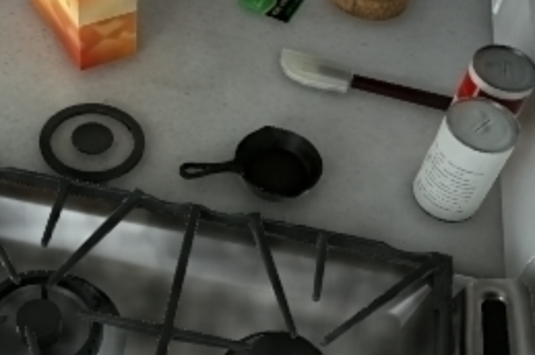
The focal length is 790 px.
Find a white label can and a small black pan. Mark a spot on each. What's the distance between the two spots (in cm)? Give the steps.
White label can: at (451, 188), depth ≈ 80.7 cm
Small black pan: at (281, 170), depth ≈ 85.7 cm
Gap in the image plane ≈ 17.0 cm
Depth gap = 85.7 - 80.7 = 5.0 cm
Straight-line distance = √(gap in the image plane² + depth gap²) = √(17.0² + 5.0²) = 17.7 cm
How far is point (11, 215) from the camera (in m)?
0.794
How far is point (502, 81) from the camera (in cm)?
82.3
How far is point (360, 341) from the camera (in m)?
0.788
